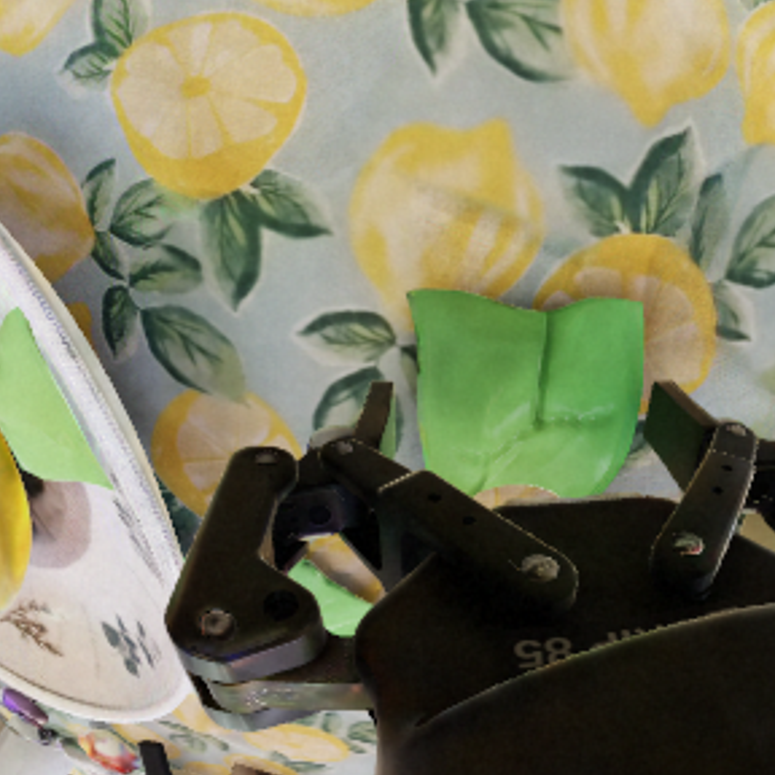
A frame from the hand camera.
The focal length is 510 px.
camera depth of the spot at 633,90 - 157 mm
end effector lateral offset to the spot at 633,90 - right by 41 mm
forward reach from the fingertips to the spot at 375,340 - 21 mm
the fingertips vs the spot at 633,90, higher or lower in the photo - lower
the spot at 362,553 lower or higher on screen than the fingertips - lower
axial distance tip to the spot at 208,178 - 19 mm
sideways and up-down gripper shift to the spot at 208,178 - left by 113 mm, up by 74 mm
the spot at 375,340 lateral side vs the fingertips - left
